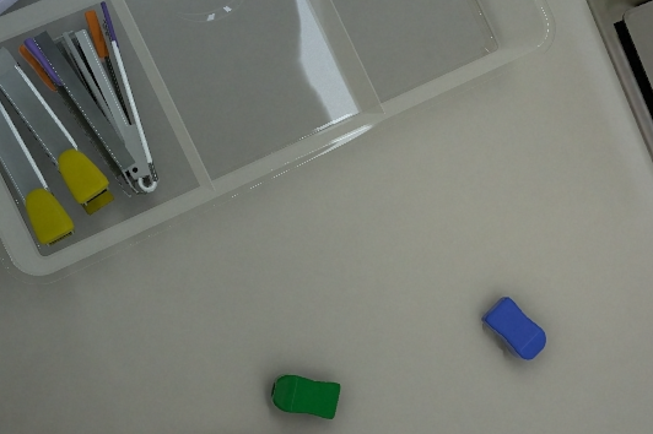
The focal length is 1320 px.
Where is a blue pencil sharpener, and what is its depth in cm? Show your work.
Position in the image: (512, 330)
Opposite edges: (492, 307), (538, 353)
Size in the image = √((538 - 492)² + (353 - 307)²) = 65 px
True size ≈ 3.6 cm
Distance from the camera = focal length · true size / size in the image = 1320 · 3.6 / 65 = 73.1 cm
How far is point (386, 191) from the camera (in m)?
0.733
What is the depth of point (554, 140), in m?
0.764
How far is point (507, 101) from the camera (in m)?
0.759
